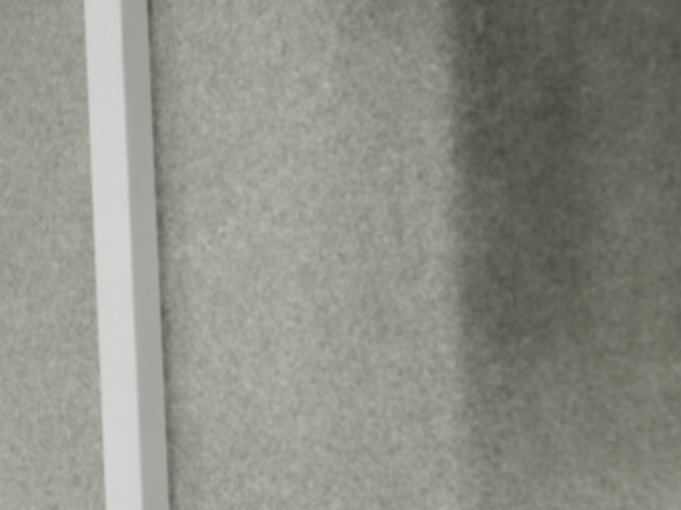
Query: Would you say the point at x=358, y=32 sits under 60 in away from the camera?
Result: Yes
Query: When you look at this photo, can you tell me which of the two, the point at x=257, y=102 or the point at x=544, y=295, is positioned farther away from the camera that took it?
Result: It would be the point at x=257, y=102.
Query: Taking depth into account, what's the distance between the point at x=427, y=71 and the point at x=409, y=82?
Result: About 1.0 in apart.
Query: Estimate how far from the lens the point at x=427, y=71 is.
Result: 32.0 in, roughly.
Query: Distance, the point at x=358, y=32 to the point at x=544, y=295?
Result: approx 15.4 in
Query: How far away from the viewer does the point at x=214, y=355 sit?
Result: Approximately 36.5 in.
